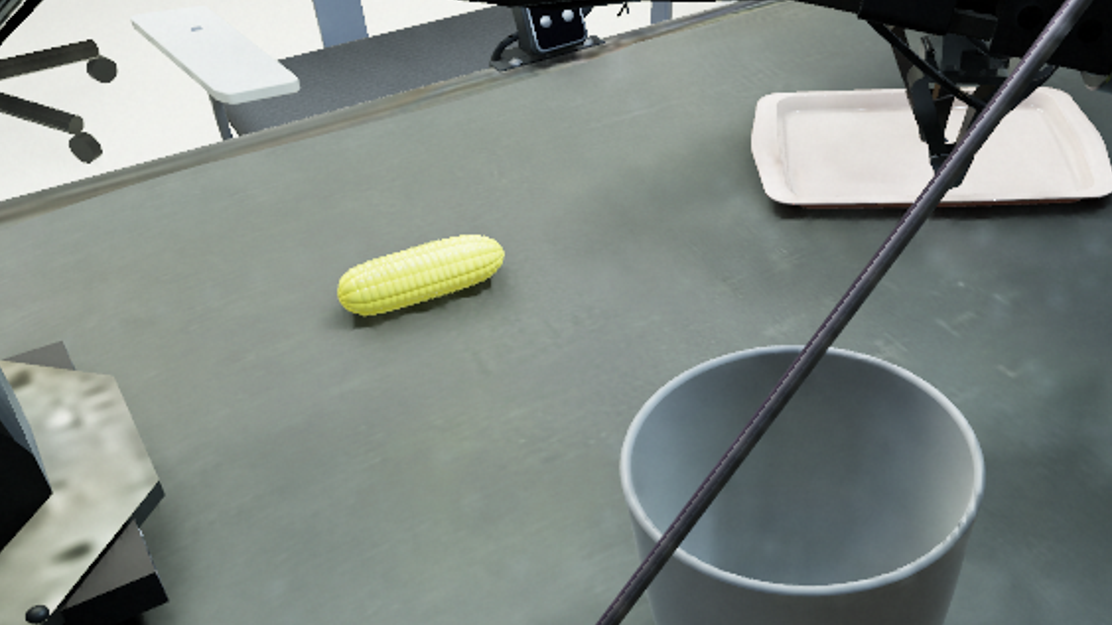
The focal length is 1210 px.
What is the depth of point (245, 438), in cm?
59.1
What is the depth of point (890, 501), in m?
0.48
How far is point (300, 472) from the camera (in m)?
0.57
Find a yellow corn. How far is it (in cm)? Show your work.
Position in the image: (413, 280)
Opposite edges: (339, 298), (502, 249)
Size in the image = √((502 - 339)² + (298 - 249)²) = 170 px
Physical size ≈ 9.2 cm
Depth = focal length · physical size / size in the image = 1210 · 9.2 / 170 = 65.5 cm
